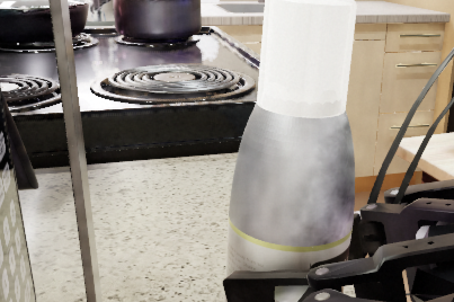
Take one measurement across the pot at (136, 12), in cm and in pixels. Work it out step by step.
True size ≈ 18.0 cm
Edge pixels: (113, 16), (201, 17)
Size in the image = sqrt((201 - 113)^2 + (17 - 16)^2) = 88 px
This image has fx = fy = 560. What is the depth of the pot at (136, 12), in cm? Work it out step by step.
Distance from the camera = focal length * true size / size in the image = 560 * 18.0 / 88 = 114.5 cm
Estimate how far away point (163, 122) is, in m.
0.666
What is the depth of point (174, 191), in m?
0.588
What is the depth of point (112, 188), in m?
0.590
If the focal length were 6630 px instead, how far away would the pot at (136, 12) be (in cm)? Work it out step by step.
Distance from the camera = focal length * true size / size in the image = 6630 * 18.0 / 88 = 1356.1 cm
